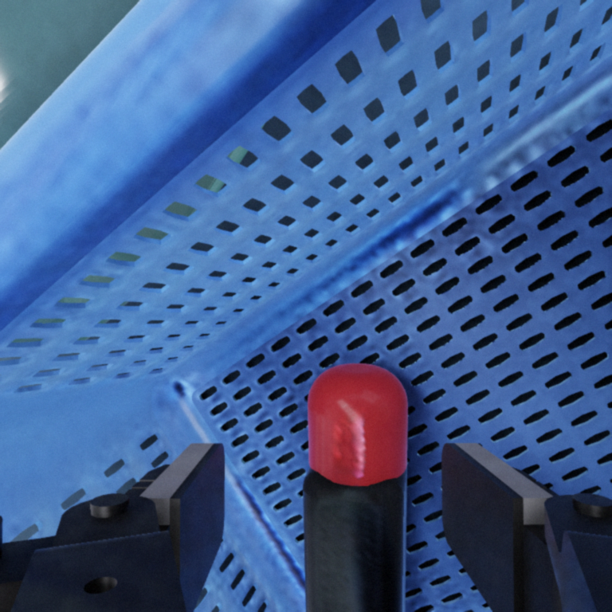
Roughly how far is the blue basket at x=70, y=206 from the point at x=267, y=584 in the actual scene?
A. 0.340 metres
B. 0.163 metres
B
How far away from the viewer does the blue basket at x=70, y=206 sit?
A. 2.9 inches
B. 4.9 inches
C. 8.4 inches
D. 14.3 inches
A
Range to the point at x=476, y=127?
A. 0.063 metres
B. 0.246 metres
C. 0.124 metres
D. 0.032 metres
C
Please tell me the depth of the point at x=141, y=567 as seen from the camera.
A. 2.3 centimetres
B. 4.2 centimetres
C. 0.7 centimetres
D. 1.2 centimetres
B
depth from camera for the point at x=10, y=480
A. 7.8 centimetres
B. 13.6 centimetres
B
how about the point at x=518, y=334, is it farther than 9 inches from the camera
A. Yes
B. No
B
